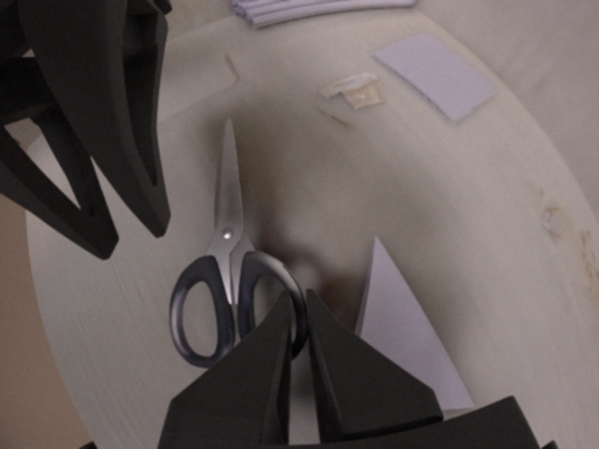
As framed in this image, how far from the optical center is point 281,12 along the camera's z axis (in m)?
0.212

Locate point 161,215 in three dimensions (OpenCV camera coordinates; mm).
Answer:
(-44, -3, 77)

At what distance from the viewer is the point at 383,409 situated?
0.123 ft

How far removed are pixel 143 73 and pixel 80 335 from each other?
7.36 inches

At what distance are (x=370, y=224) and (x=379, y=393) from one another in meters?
0.127

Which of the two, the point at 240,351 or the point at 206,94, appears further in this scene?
the point at 206,94

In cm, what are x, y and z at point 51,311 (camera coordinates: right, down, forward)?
(-20.2, 7.1, 14.3)

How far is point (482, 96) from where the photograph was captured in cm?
19.5

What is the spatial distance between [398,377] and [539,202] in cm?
22.9

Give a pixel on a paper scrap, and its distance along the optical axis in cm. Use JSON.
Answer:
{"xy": [342, 84], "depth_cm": 19.2}

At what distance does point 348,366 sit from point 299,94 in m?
0.192

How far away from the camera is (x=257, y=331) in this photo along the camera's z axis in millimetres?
72

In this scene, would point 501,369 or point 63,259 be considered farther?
point 63,259

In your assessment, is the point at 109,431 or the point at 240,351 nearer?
the point at 240,351

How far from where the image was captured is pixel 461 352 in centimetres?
13.8

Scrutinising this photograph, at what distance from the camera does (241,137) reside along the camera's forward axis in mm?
181

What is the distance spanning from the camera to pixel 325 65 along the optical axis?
20.2 cm

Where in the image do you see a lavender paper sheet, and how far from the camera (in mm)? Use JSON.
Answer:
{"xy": [458, 98], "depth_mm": 192}

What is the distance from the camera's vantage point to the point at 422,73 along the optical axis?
200mm

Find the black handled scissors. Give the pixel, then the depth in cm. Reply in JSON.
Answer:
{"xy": [226, 221], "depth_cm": 12.1}
